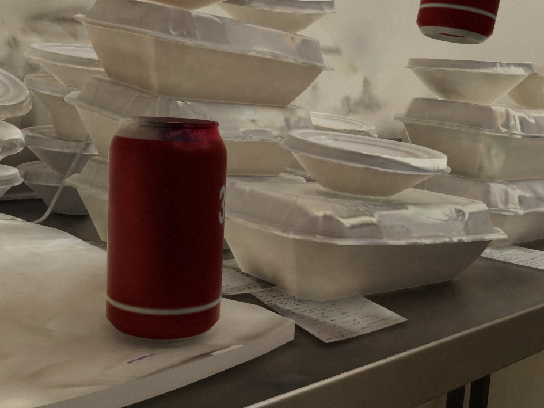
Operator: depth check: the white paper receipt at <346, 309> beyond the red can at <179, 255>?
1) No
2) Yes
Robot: 2)
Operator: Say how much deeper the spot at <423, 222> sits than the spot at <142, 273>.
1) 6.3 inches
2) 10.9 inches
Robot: 1)
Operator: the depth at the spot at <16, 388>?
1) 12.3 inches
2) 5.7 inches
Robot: 1)
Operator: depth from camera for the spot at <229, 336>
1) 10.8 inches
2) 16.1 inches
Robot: 2)
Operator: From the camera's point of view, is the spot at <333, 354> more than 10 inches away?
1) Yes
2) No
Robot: 1)
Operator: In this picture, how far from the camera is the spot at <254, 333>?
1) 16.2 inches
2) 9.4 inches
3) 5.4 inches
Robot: 1)
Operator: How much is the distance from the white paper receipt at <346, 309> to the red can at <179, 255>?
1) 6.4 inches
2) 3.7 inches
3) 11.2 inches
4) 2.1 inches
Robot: 1)
